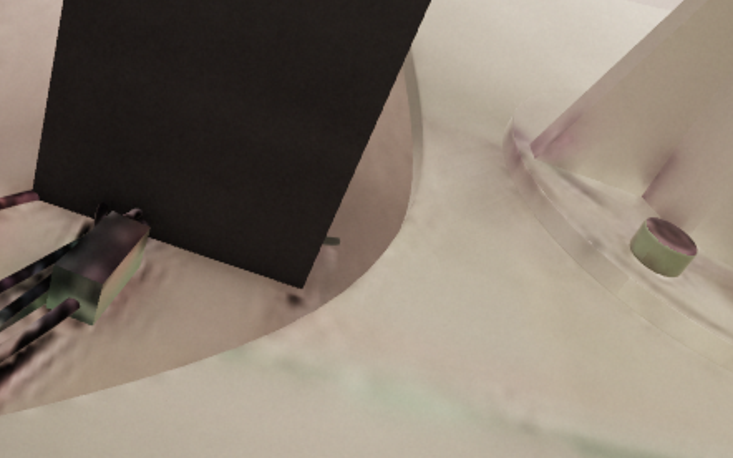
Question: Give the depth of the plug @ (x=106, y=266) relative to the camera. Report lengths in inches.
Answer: 12.8 inches

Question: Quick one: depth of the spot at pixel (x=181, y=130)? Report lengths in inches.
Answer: 13.7 inches

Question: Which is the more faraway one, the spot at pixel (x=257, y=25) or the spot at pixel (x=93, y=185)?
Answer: the spot at pixel (x=93, y=185)

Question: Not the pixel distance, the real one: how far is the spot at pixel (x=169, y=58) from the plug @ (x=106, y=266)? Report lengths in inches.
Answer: 3.6 inches

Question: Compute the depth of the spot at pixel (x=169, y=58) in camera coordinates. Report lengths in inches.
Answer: 13.0 inches

